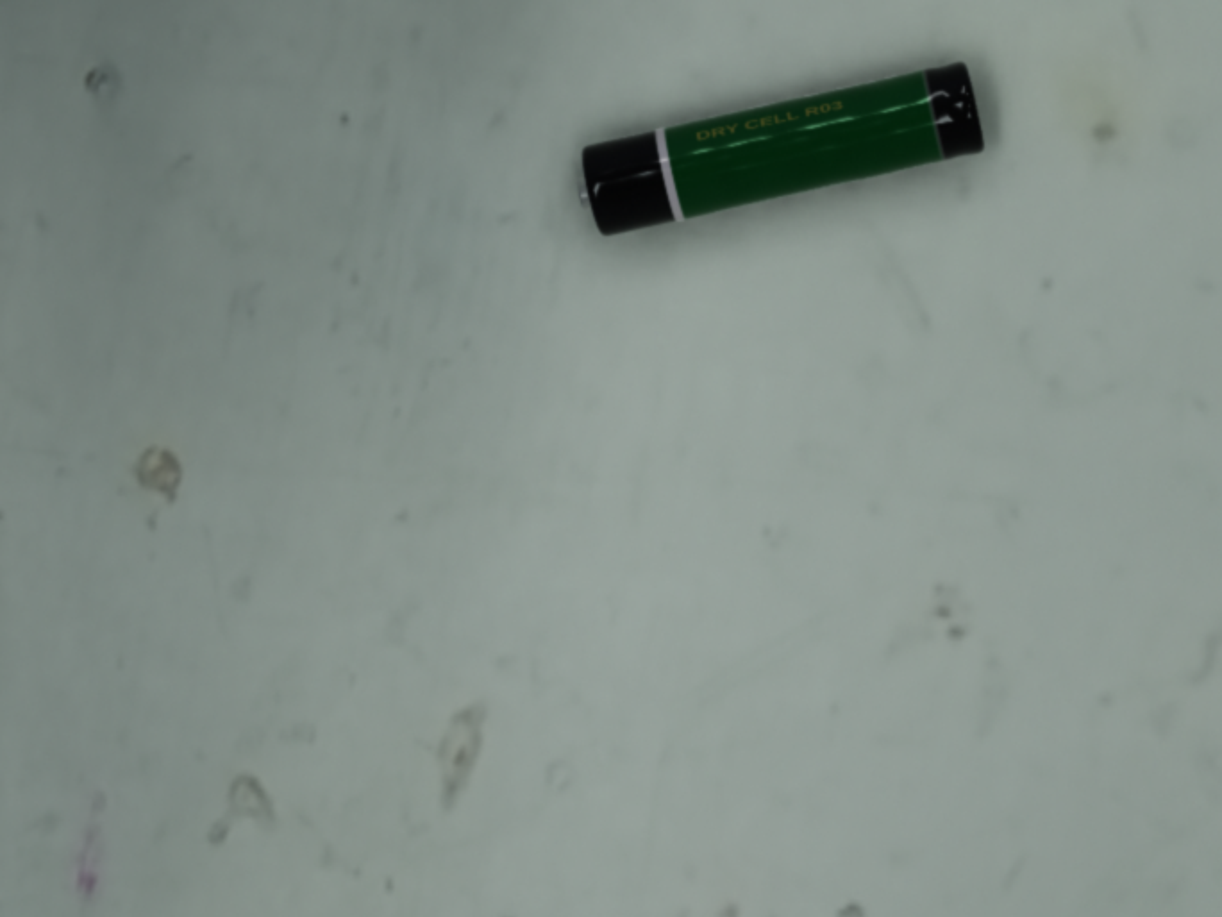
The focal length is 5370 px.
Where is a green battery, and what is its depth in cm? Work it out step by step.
Pixel: (888, 142)
Edges: (578, 195), (976, 105)
Size in the image = √((976 − 578)² + (195 − 105)²) = 408 px
Physical size ≈ 4.4 cm
Depth = focal length × physical size / size in the image = 5370 × 4.4 / 408 = 57.9 cm
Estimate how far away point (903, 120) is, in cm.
57.5
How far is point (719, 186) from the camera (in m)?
0.58
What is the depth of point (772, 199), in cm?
58.0
